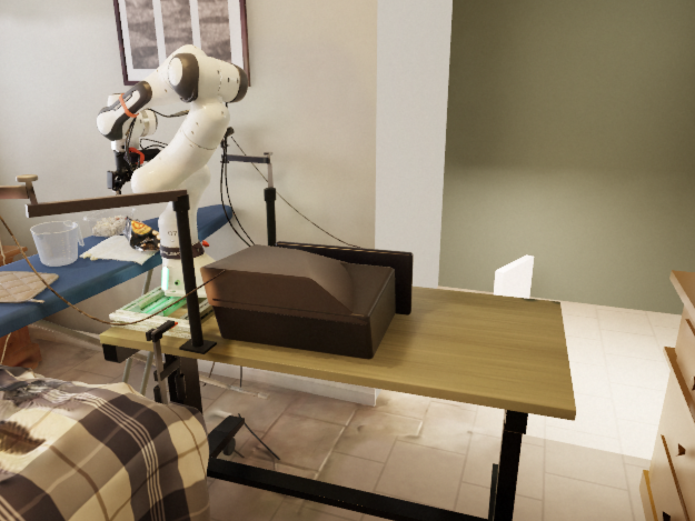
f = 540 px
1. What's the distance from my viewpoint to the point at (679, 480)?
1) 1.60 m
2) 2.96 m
1) 1.60 m
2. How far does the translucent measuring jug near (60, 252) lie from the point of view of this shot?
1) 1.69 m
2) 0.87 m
1) 1.69 m
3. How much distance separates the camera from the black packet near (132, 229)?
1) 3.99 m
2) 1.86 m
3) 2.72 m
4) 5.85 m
2) 1.86 m
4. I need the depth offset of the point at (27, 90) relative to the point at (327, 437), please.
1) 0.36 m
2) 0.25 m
1) 0.36 m
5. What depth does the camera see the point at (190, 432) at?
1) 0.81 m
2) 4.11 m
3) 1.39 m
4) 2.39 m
3) 1.39 m
